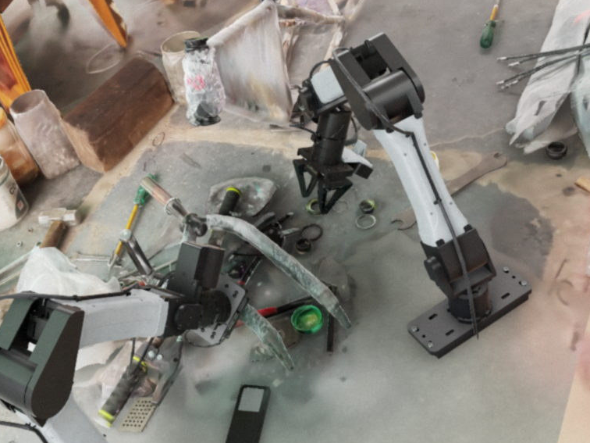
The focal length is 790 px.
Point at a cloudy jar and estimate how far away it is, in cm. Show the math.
Position in the image: (33, 105)
Edge pixels: (23, 93), (64, 174)
Size in pixels = √((64 - 23)² + (174 - 93)²) = 91 px
Physical size ≈ 20.9 cm
Distance from the camera = focal length · physical size / size in pixels = 790 · 20.9 / 91 = 181.4 cm
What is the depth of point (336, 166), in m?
1.463
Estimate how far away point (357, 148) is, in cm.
152.3
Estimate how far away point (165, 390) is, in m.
1.291
